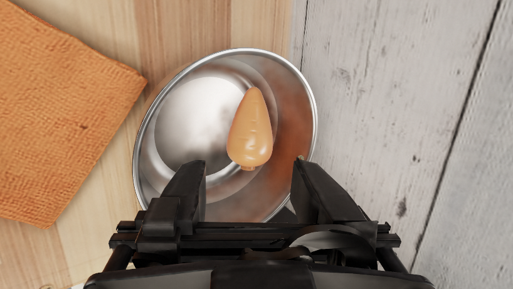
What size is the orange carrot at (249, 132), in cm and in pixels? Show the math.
Physical size ≈ 5.7 cm
Opposite edges: (249, 88), (249, 170)
Size in the image = 170 − 88 = 82 px
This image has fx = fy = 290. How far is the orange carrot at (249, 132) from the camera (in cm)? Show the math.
Distance from the camera = focal length × physical size ÷ size in the image = 290 × 5.7 ÷ 82 = 20.2 cm
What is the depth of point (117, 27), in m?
0.16
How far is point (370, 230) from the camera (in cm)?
9.3
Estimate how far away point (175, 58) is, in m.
0.18
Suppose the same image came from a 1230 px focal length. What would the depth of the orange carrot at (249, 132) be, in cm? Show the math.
Distance from the camera = focal length × physical size ÷ size in the image = 1230 × 5.7 ÷ 82 = 85.5 cm
